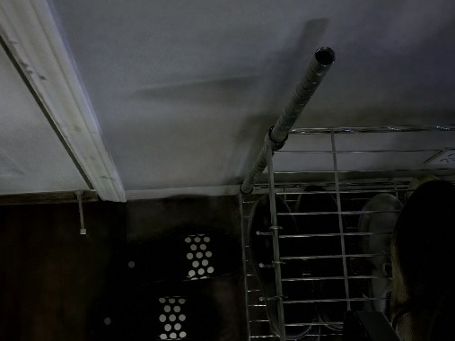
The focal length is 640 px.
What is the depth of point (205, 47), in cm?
71.3
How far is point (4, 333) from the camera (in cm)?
143.7
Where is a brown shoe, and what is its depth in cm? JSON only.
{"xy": [433, 294], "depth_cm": 80.6}
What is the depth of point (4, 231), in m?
1.496
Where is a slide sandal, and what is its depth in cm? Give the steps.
Location: (200, 247)
Edges: (174, 230), (180, 278)
Size in pixels = sqrt((180 - 174)^2 + (278 - 230)^2) = 48 px
Actual size: about 10.7 cm
Depth = focal length * actual size / size in pixels = 640 * 10.7 / 48 = 142.7 cm
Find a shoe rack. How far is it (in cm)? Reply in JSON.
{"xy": [304, 94], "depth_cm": 73.4}
